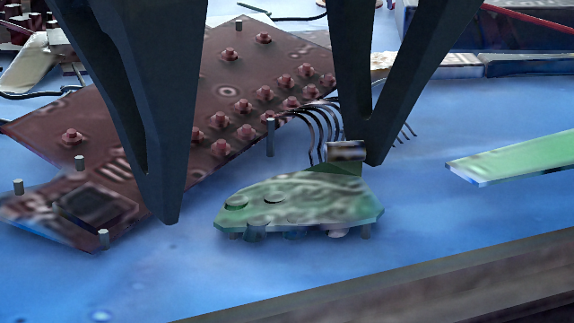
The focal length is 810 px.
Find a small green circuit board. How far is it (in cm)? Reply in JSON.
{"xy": [339, 204], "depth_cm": 24.3}
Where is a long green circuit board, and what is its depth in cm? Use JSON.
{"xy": [512, 156], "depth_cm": 26.4}
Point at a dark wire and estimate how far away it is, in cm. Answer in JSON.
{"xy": [70, 86], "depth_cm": 34.0}
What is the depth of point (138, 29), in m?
0.17
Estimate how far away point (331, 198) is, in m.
0.25
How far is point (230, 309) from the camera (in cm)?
12.3
